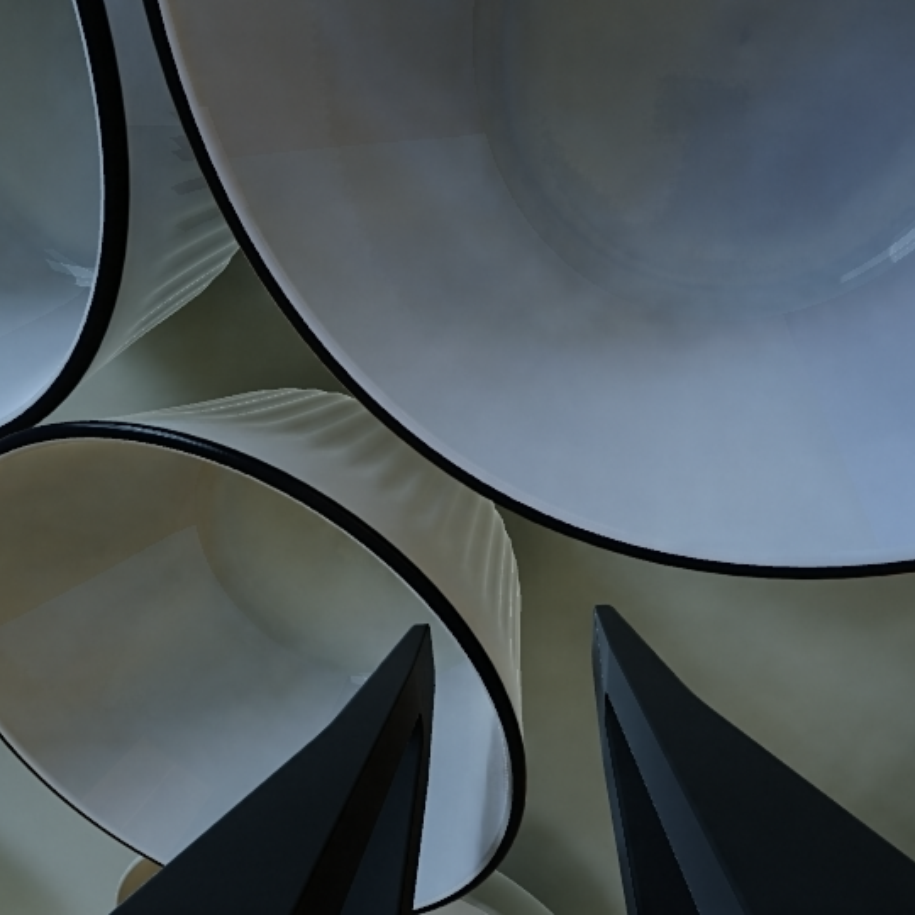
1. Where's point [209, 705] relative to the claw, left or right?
left
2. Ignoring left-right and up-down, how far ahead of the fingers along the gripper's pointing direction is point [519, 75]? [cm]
3.2 cm
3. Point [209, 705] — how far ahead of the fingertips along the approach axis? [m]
0.025 m
